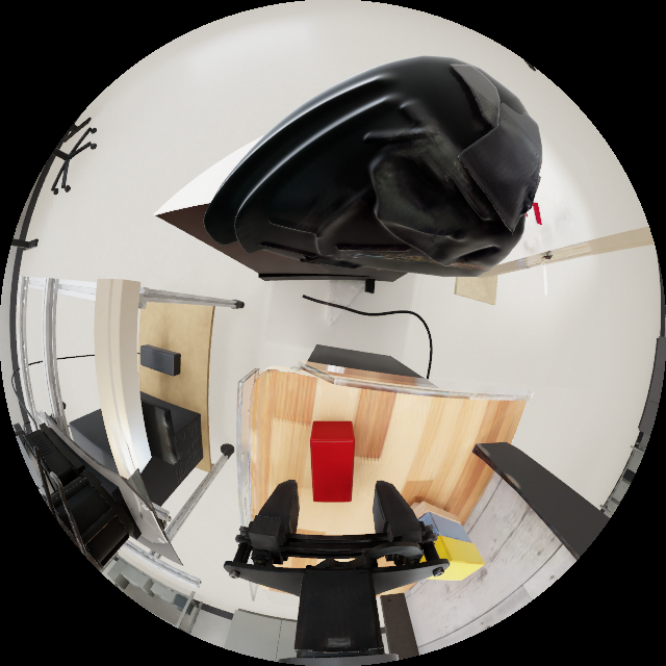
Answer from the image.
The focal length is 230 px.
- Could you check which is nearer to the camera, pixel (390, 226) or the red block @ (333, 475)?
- the red block @ (333, 475)
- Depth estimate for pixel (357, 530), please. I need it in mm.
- About 176 millimeters.
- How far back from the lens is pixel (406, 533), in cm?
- Roughly 7.3 centimeters from the viewpoint.
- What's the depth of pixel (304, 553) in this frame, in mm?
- Its depth is about 75 millimeters.
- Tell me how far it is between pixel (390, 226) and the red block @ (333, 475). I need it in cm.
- It comes to 19.3 centimeters.
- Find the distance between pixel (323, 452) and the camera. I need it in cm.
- Pixel (323, 452) sits about 13.6 centimeters away.
